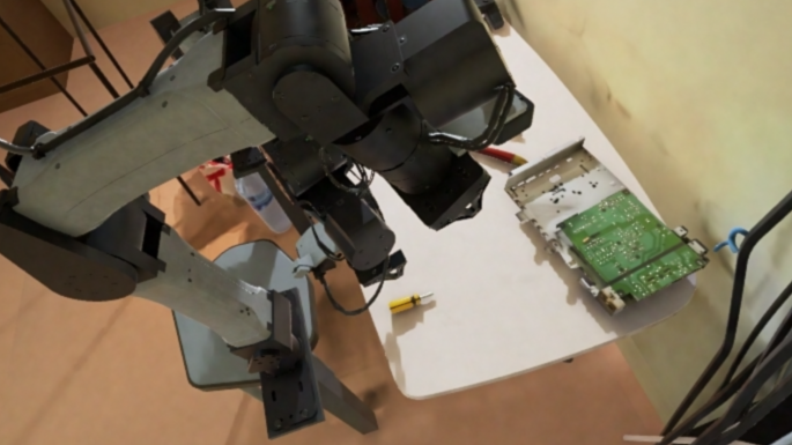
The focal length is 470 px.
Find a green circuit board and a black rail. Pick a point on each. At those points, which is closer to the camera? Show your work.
Green circuit board: pixel (633, 253), depth ≈ 65.0 cm
Black rail: pixel (784, 207), depth ≈ 51.0 cm
Comparison: 51.0 < 65.0
Answer: black rail
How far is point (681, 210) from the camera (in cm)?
75.9
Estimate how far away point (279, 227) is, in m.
1.553
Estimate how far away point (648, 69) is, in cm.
72.0
